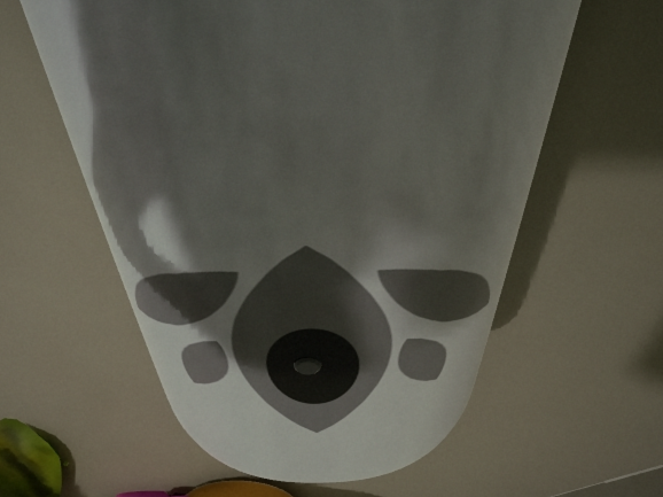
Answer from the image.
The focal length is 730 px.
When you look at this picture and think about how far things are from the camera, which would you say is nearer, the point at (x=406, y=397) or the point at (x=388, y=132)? the point at (x=388, y=132)
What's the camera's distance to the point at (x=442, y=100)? 3.1 inches
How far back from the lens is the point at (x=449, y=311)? 4.5 inches
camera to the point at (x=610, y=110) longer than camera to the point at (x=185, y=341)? yes
